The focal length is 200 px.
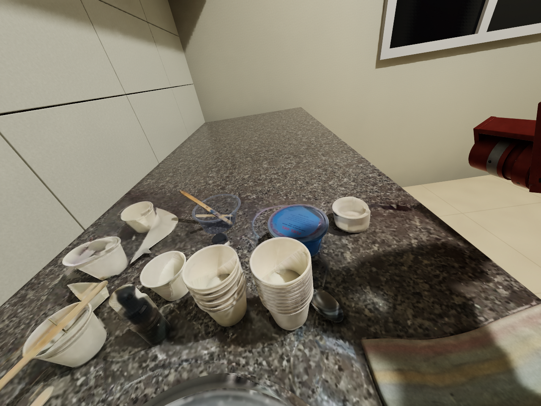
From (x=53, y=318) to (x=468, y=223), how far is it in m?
1.940

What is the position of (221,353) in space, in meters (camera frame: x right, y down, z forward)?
(-0.052, 0.157, 0.207)

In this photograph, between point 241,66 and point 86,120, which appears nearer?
point 86,120

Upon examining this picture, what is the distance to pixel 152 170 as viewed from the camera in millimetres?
718

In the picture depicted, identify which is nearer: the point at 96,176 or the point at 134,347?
the point at 134,347

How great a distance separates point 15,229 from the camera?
0.325 m

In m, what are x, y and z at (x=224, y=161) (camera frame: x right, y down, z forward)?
(-0.161, -0.143, 0.686)

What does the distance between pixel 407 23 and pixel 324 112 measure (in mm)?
638

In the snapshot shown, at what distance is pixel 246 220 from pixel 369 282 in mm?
231

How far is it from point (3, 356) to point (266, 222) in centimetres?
37.1

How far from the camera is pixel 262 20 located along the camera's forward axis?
3.717ft

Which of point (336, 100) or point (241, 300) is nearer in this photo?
point (241, 300)

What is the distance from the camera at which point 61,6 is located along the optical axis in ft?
1.511

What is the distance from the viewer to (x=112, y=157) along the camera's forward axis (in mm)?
546

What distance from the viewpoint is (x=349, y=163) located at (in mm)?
539

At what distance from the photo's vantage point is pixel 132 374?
202 mm

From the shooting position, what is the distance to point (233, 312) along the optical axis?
0.698 ft
